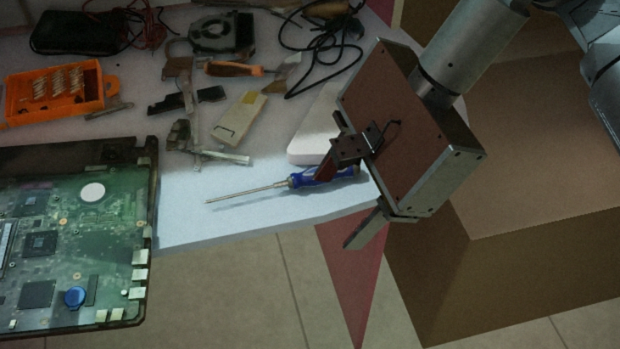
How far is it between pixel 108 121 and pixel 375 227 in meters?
0.424

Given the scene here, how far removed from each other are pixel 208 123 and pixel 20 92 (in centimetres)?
27.7

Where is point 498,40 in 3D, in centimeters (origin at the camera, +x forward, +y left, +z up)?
(43.9, -14.8, 10.5)

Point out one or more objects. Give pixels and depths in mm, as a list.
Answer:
- beige rectangular block (236, 125): 753 mm
- black rounded case (47, 30): 848 mm
- laptop cooling fan (206, 40): 861 mm
- orange bit holder tray (91, 100): 774 mm
- blue screwdriver (300, 177): 683 mm

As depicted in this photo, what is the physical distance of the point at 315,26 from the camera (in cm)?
91.0

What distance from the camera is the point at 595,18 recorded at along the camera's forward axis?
0.409 m

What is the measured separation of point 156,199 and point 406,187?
0.340m

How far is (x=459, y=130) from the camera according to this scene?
1.551 feet

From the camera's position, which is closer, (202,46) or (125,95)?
(125,95)

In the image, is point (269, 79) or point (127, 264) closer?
point (127, 264)

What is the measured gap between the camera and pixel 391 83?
50.9 cm

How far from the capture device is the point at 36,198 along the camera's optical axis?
667 millimetres

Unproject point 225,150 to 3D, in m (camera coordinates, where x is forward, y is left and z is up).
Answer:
(0.737, 0.112, 0.031)

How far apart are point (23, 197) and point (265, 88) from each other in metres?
0.345

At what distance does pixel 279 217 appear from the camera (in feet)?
2.201

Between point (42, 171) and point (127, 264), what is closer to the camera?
point (127, 264)

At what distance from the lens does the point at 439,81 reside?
1.525 feet

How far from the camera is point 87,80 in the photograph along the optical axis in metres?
0.800
